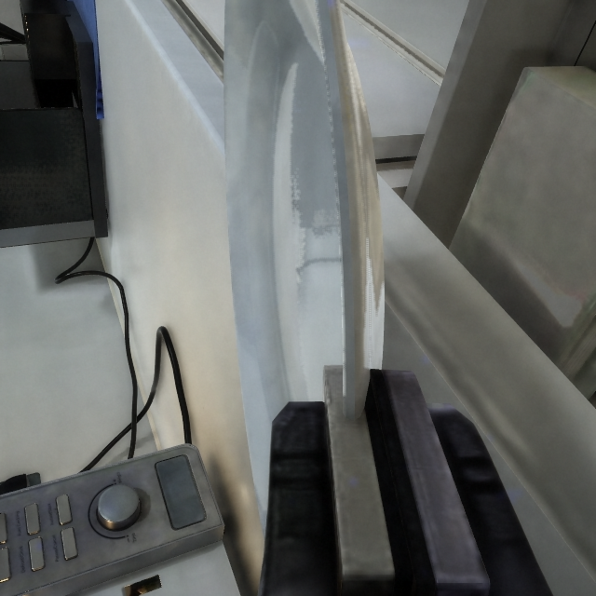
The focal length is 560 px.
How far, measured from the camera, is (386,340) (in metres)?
0.24

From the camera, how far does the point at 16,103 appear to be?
0.75 metres

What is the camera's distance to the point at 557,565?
0.18m

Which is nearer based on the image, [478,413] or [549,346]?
[478,413]

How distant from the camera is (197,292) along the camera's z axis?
17.93 inches

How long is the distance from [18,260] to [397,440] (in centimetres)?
114.4

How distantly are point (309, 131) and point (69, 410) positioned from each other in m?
0.82

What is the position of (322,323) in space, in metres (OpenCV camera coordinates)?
(0.006, 0.007, 0.146)

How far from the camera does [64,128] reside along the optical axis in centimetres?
78.2

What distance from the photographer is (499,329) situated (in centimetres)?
29.4

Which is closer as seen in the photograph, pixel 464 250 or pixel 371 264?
pixel 371 264

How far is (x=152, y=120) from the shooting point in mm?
498

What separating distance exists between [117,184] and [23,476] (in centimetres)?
40.5

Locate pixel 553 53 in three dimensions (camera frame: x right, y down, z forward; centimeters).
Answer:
(15.7, -15.0, 34.6)

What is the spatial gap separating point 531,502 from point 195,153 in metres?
0.30

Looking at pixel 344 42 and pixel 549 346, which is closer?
pixel 344 42

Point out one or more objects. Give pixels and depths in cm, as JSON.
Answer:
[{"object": "power cord", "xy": [185, 418], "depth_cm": 57.7}]

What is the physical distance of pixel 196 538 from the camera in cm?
44.1
